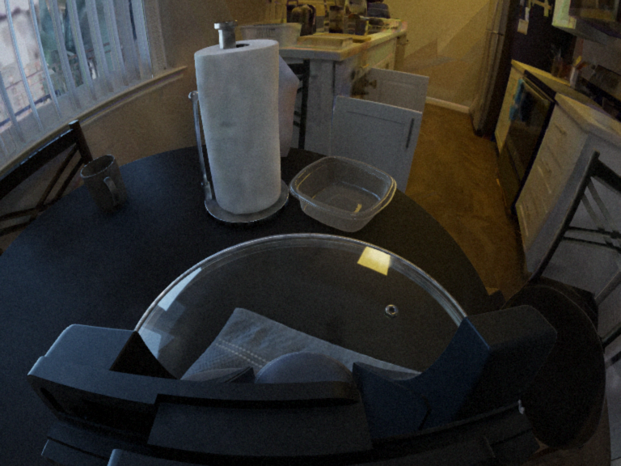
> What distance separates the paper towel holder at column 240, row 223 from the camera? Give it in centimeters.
50.7 centimeters.
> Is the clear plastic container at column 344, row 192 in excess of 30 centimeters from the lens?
Yes.
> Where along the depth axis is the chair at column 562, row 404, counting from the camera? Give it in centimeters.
46.2 centimeters.
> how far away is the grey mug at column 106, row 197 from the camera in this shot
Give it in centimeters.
52.1 centimeters.
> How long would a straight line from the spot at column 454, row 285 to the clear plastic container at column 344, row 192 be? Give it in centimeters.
28.5 centimeters.
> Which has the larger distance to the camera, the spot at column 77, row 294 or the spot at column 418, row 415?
The spot at column 77, row 294.
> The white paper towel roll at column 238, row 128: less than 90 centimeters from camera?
Yes.
